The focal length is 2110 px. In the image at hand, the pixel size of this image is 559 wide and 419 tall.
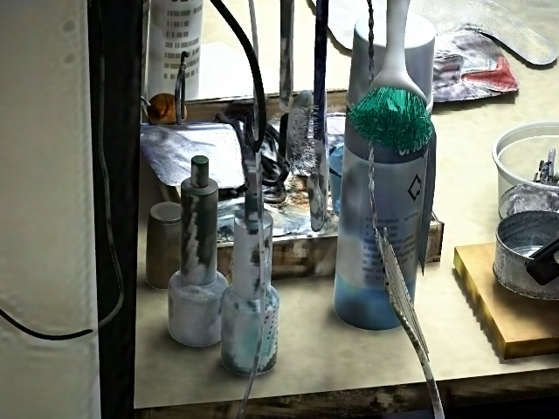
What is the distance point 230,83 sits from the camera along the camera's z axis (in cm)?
203.9

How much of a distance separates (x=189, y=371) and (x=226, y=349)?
0.115ft

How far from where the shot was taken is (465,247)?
1779mm

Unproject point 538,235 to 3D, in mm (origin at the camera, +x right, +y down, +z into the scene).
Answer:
(215, 21, 1756)

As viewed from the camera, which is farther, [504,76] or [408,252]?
[504,76]

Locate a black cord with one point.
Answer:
[253,69]

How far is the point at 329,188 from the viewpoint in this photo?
1.864 meters

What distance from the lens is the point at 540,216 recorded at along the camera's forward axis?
174.7cm

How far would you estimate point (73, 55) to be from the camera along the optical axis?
1.171 m

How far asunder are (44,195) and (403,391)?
52.0cm

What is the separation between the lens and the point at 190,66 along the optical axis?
1.968 m

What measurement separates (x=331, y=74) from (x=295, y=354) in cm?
46.5

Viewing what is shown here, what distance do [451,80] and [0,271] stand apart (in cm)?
86.0

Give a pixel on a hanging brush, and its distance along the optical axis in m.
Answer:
(295, 123), 1.443 m

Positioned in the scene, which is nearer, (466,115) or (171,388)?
(171,388)

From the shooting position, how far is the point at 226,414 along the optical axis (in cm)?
163.1

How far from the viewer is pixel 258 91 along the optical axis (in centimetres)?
140.9

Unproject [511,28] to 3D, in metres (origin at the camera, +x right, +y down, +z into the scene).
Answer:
(0.233, -0.182, 2.127)

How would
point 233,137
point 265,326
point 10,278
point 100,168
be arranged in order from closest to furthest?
point 10,278 < point 100,168 < point 265,326 < point 233,137
